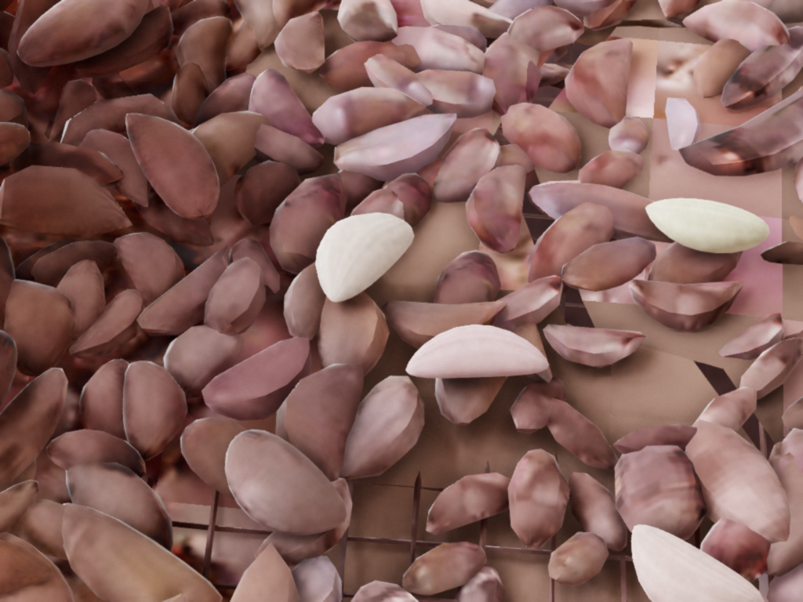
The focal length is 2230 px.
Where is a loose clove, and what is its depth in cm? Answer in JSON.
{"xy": [295, 484], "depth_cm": 35.9}
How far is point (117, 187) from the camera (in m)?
0.42
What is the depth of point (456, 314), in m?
0.40
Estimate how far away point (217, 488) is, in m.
0.38
